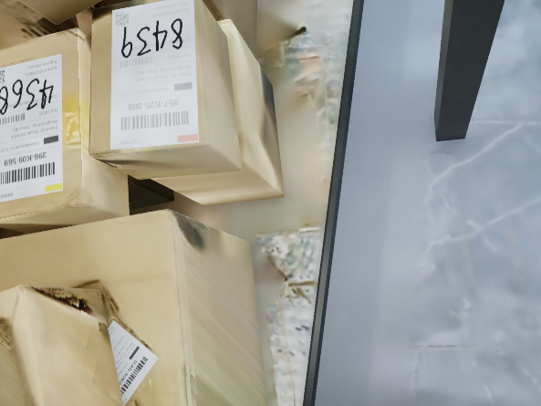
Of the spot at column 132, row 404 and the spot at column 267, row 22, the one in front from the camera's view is the spot at column 132, row 404.
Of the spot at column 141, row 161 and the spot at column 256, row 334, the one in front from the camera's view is the spot at column 141, row 161.
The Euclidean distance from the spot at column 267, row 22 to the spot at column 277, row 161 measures 201 mm.
